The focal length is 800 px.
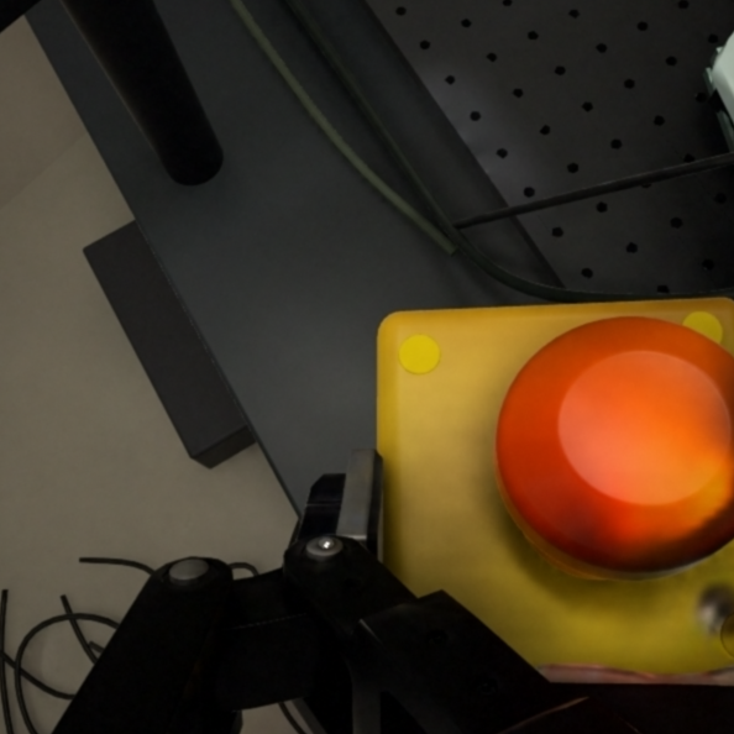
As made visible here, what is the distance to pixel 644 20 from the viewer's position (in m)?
0.41

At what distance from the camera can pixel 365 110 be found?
1.330ft

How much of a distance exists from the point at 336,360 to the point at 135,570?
840 millimetres

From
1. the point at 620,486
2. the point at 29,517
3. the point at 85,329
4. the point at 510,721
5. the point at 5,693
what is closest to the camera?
the point at 510,721

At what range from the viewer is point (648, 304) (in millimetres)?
155

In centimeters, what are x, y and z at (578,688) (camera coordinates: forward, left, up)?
(9.1, -2.4, -3.7)

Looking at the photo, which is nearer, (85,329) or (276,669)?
(276,669)

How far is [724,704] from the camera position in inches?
3.46

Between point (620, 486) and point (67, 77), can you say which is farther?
point (67, 77)

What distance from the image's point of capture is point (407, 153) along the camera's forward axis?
1.362 ft

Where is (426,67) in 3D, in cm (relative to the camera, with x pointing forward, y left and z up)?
(41.7, -3.1, 15.7)

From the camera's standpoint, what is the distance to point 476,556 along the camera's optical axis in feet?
0.47

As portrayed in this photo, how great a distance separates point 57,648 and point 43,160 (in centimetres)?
76.1

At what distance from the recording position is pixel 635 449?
109 millimetres

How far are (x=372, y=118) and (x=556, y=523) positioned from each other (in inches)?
12.91

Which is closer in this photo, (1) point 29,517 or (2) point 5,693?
(2) point 5,693

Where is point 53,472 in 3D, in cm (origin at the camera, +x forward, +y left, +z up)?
(116.4, 45.3, -15.3)

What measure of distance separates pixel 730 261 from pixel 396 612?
1.102 feet

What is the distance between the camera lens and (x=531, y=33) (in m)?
0.42

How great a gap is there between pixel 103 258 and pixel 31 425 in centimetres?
27.1

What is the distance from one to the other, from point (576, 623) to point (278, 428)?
0.831ft

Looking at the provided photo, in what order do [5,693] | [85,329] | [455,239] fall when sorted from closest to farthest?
[455,239] → [5,693] → [85,329]

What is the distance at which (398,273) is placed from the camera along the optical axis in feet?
1.30
